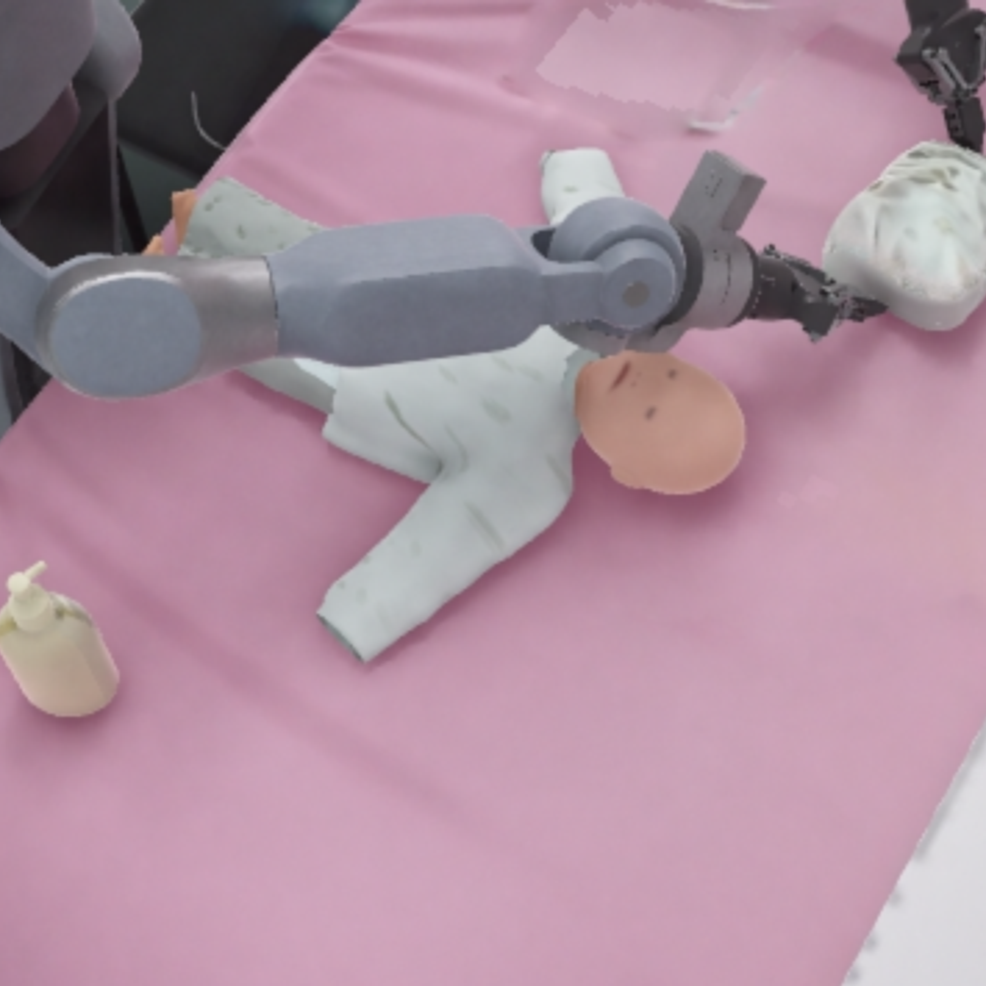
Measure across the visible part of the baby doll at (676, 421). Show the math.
Real span: about 12.4 cm
Opposite edges: (577, 419), (743, 424)
Span in pixels = sqrt((743 - 577)^2 + (424 - 419)^2) = 166 px
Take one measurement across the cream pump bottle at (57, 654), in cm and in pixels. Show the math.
Real span: about 7.1 cm
Opposite edges: (14, 676), (99, 633)
Span in pixels = sqrt((99 - 14)^2 + (676 - 633)^2) = 95 px
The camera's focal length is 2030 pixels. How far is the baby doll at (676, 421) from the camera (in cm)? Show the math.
Depth = focal length * real span / span in pixels = 2030 * 12.4 / 166 = 151.6 cm
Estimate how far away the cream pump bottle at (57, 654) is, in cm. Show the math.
Depth = focal length * real span / span in pixels = 2030 * 7.1 / 95 = 151.7 cm
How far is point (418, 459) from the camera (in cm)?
158.1
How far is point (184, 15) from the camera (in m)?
2.28
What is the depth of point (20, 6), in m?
1.44
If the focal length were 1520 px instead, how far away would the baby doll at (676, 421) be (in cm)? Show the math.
Depth = focal length * real span / span in pixels = 1520 * 12.4 / 166 = 113.5 cm
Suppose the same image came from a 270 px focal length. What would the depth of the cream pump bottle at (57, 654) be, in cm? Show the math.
Depth = focal length * real span / span in pixels = 270 * 7.1 / 95 = 20.2 cm
